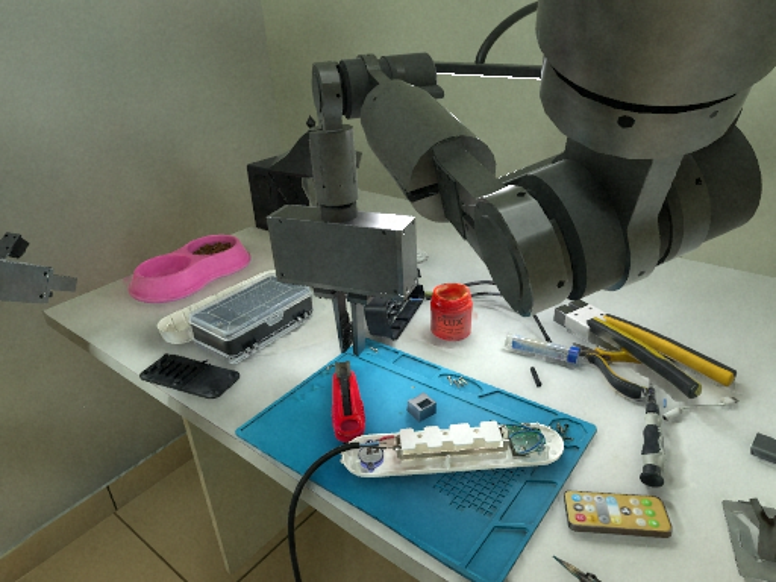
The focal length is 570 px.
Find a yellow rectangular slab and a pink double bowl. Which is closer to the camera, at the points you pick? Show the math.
Yellow rectangular slab: pixel (623, 516), depth ≈ 50.4 cm
Pink double bowl: pixel (150, 281), depth ≈ 91.8 cm
Depths: 50.4 < 91.8
Answer: yellow rectangular slab
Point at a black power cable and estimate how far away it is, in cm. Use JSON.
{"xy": [349, 444], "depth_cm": 56.7}
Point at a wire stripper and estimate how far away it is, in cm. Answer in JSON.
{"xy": [608, 328], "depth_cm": 72.6}
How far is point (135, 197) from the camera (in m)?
1.347
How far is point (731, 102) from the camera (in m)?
0.225
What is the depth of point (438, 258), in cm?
101.5
